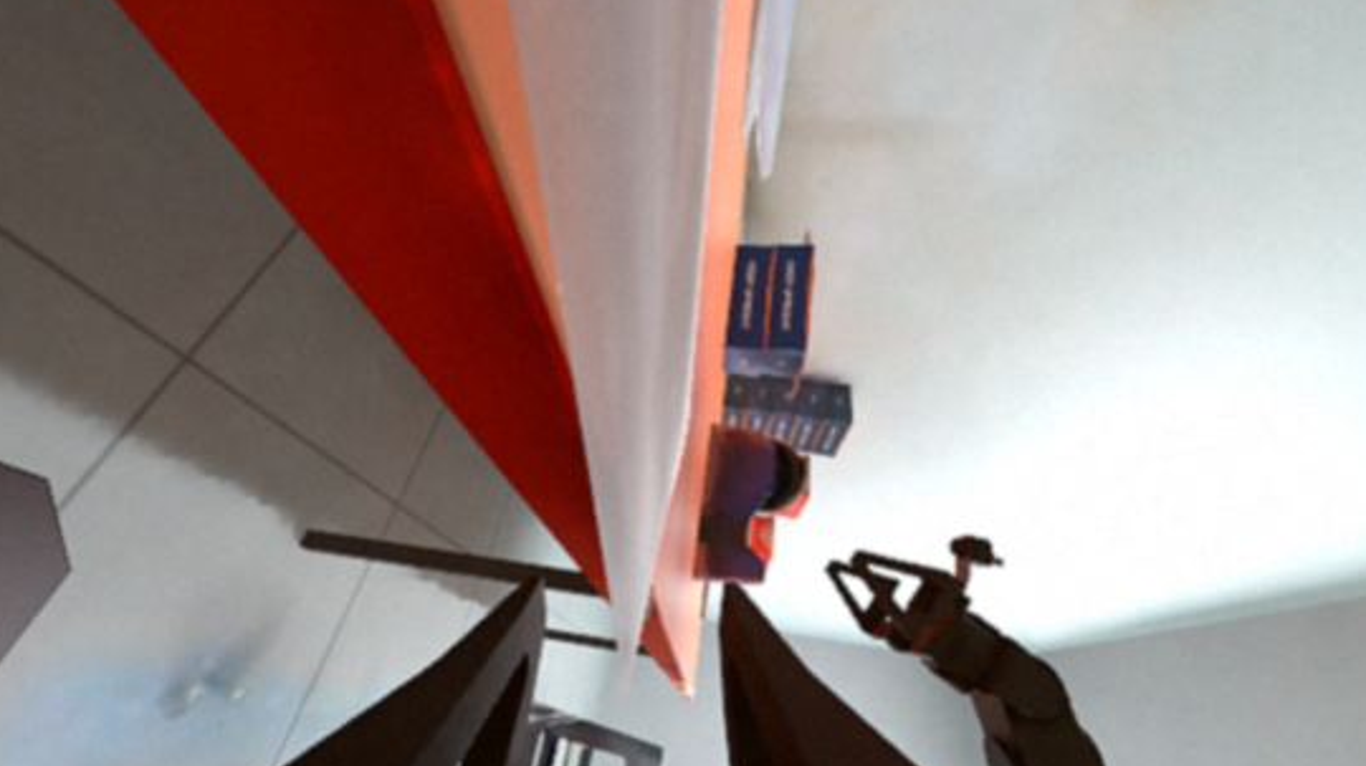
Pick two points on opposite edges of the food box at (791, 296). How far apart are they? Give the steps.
Physical size ≈ 19.7 cm
Opposite edges: (782, 376), (797, 245)
Apparent size = √((797 - 782)² + (376 - 245)²) = 132 px
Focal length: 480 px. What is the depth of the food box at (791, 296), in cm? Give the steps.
Depth = focal length · physical size / apparent size = 480 · 19.7 / 132 = 71.6 cm
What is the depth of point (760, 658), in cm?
7.5
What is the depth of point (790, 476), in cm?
52.2
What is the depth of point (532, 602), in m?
0.094
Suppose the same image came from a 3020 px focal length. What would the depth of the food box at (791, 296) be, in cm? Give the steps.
Depth = focal length · physical size / apparent size = 3020 · 19.7 / 132 = 450.7 cm
